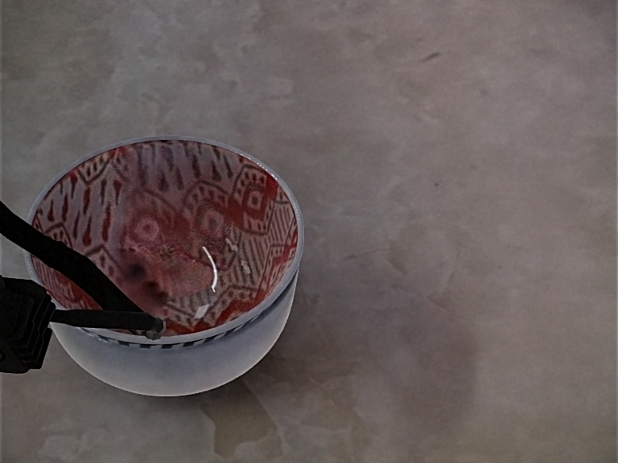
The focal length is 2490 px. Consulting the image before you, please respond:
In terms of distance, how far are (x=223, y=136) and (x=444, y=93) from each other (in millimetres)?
114

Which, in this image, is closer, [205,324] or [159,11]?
[205,324]

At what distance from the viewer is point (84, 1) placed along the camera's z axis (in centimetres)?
129.9

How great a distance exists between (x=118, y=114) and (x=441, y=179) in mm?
166

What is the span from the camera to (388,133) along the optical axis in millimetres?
1231

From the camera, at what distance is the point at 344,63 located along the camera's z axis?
4.152ft

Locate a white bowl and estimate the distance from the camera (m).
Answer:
(136, 371), 1.066 m

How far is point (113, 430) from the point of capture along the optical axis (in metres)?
1.105

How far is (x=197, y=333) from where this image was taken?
104.5cm

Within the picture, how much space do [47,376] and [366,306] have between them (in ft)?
0.495

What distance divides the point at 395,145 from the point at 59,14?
198 millimetres

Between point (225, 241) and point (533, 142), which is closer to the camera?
point (225, 241)

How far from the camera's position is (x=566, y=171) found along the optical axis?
1.212m

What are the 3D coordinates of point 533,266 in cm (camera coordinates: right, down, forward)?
(10.6, 1.6, 117.0)

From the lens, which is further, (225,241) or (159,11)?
(159,11)

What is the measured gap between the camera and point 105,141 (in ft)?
4.031

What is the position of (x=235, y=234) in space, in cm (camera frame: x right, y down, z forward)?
(-3.3, 0.1, 113.1)

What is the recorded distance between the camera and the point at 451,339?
3.740 ft
